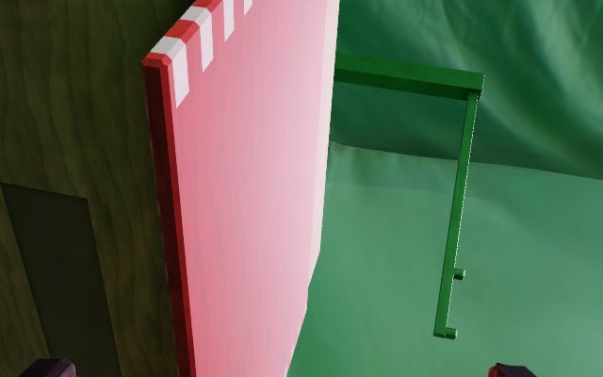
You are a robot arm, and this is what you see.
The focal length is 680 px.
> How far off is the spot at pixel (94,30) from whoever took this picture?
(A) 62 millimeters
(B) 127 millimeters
(B)
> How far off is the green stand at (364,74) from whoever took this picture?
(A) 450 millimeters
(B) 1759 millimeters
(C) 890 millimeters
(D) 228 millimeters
(A)
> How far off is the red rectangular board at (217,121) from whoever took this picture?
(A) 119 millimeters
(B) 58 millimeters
(A)
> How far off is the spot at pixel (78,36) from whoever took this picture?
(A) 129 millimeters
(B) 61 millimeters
(A)
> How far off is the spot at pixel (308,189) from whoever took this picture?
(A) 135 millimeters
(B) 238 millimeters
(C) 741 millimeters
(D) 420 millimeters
(B)
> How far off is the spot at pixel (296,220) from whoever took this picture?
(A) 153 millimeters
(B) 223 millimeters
(B)
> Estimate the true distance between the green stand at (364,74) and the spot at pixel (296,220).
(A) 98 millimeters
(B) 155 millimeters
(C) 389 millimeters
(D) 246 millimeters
(D)
